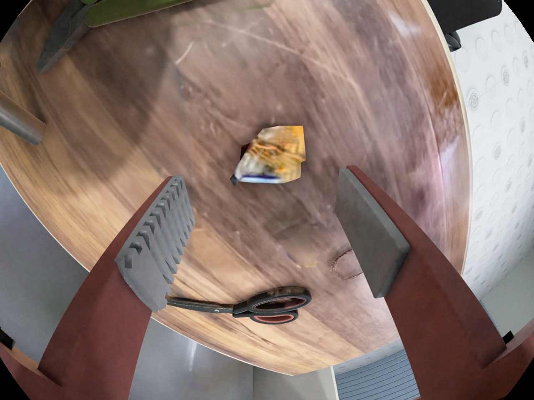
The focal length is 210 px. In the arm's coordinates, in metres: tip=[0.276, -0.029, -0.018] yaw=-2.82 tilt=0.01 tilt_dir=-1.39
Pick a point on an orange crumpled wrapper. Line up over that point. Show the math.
Orange crumpled wrapper: pixel (275, 166)
Going straight down, the gripper lands at: (261, 162)
Error right in the picture ≈ 0.007 m
Error up in the picture ≈ -0.001 m
Picture right, in the arm's axes = (cos(yaw), sin(yaw)) = (cos(-2.82), sin(-2.82)) = (-0.949, -0.316)
Picture up, in the arm's axes = (-sin(yaw), cos(yaw)) = (0.316, -0.949)
Move = error right × picture right + error up × picture up = 0.007 × (-0.949, -0.316) + (-0.001) × (0.316, -0.949) = (-0.007, -0.001) m
Goal = tip + move = (0.276, -0.029) + (-0.007, -0.001) = (0.269, -0.030) m
Distance to move = √((-0.007)² + (-0.001)²) = 0.007 m
Lined up before the move (within 0.02 m)? 0.007 < 0.02, so yes
